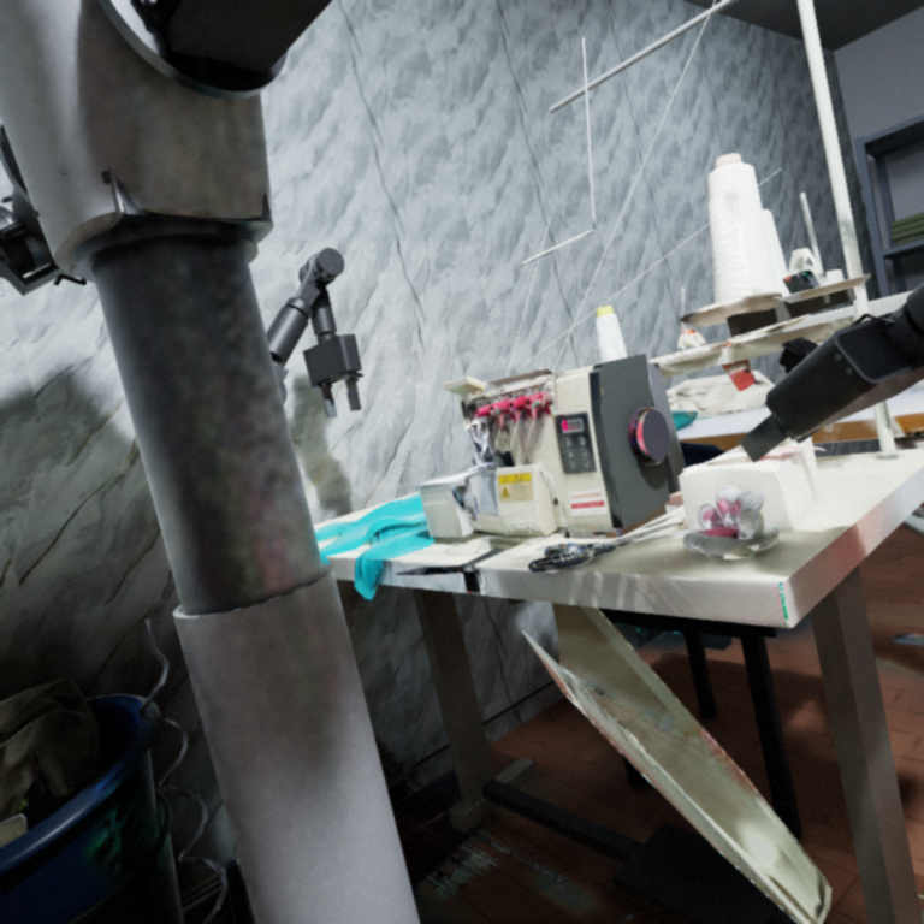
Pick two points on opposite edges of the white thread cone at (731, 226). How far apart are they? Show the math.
Actual size ~ 5.7 cm
Edge pixels: (710, 230), (763, 221)
Size in pixels = sqrt((763 - 710)**2 + (230 - 221)**2) = 54 px
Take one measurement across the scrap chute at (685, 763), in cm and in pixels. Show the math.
Actual size ~ 8.2 cm
Edge pixels: (656, 789), (713, 739)
Size in pixels = sqrt((713 - 656)**2 + (789 - 739)**2) = 76 px
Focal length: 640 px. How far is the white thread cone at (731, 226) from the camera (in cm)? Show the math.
Depth = focal length * actual size / size in pixels = 640 * 5.7 / 54 = 67.6 cm
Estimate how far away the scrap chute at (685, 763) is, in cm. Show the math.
Depth = focal length * actual size / size in pixels = 640 * 8.2 / 76 = 69.1 cm
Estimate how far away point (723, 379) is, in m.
2.254
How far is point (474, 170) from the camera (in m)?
2.072
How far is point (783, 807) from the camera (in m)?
1.267
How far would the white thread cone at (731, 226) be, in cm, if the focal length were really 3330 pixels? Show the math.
Depth = focal length * actual size / size in pixels = 3330 * 5.7 / 54 = 351.5 cm
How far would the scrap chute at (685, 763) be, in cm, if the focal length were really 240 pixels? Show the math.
Depth = focal length * actual size / size in pixels = 240 * 8.2 / 76 = 25.9 cm
